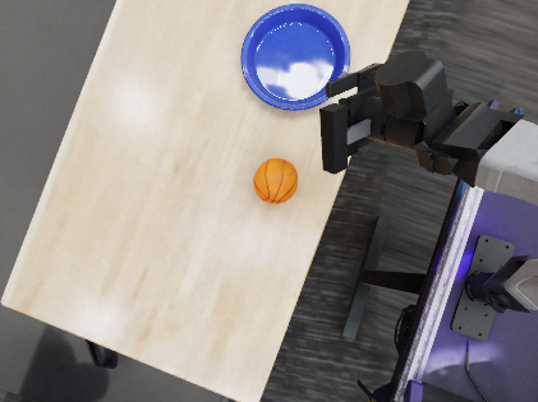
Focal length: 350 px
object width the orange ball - 0.083 m.
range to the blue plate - 0.724 m.
